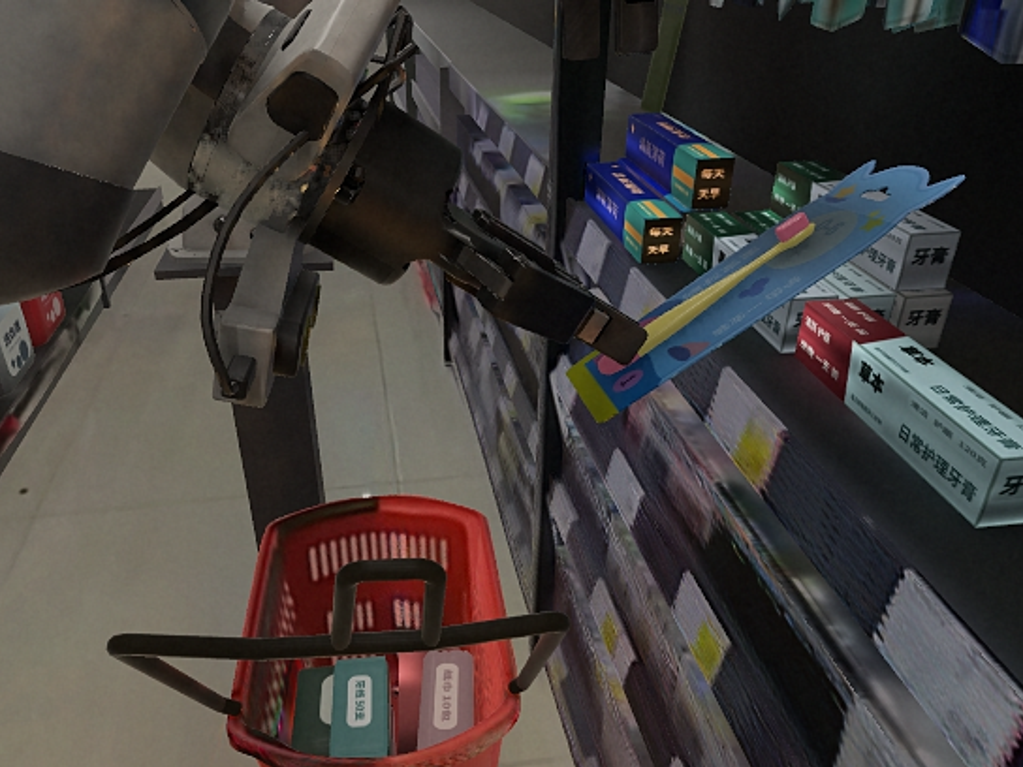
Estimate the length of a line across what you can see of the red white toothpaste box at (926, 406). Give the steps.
True size ≈ 6.4 cm
Opposite edges: (895, 451), (954, 368)
Size in the image = √((954 − 895)² + (451 − 368)²) = 102 px
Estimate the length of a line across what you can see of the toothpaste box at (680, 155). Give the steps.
True size ≈ 6.5 cm
Opposite edges: (662, 187), (694, 133)
Size in the image = √((694 − 662)² + (187 − 133)²) = 63 px
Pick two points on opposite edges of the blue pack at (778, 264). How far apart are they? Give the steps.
True size ≈ 20.3 cm
Opposite edges: (581, 398), (923, 168)
Size in the image = √((923 − 581)² + (398 − 168)²) = 412 px
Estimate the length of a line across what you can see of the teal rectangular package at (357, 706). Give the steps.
True size ≈ 7.1 cm
Opposite edges: (332, 706), (387, 706)
Size in the image = 387 − 332 = 55 px
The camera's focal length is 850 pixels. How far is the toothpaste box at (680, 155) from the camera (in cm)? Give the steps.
Depth = focal length × true size / size in the image = 850 × 6.5 / 63 = 87.7 cm
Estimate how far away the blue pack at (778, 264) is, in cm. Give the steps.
Depth = focal length × true size / size in the image = 850 × 20.3 / 412 = 41.9 cm
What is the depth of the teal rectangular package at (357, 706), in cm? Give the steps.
Depth = focal length × true size / size in the image = 850 × 7.1 / 55 = 109.7 cm
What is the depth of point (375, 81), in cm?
35.8
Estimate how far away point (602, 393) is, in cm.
44.4
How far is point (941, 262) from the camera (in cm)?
64.6
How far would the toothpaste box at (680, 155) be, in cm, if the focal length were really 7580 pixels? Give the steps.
Depth = focal length × true size / size in the image = 7580 × 6.5 / 63 = 782.1 cm
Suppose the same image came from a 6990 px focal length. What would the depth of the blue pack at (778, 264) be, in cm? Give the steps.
Depth = focal length × true size / size in the image = 6990 × 20.3 / 412 = 344.4 cm
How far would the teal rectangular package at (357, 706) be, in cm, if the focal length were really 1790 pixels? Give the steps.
Depth = focal length × true size / size in the image = 1790 × 7.1 / 55 = 231.1 cm
